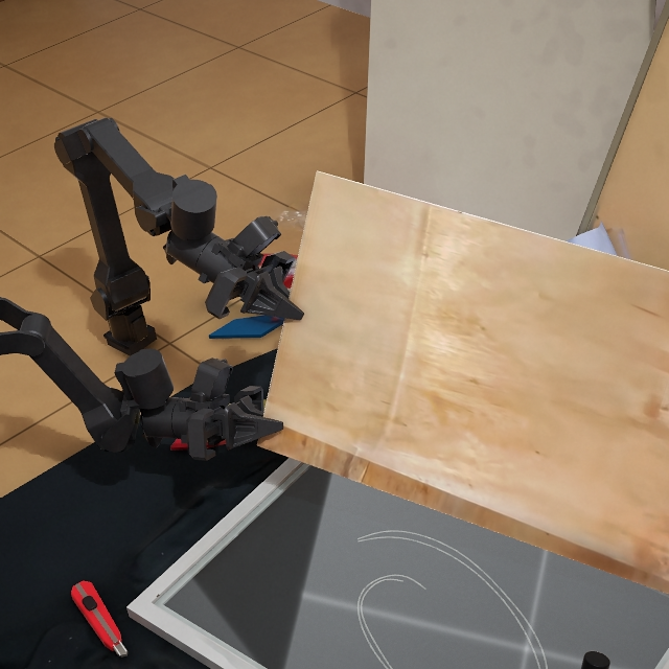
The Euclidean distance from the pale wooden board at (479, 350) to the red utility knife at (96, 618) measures 2 ft.
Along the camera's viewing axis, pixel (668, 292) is 5 ft out.
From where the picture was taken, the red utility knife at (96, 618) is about 5 ft away.
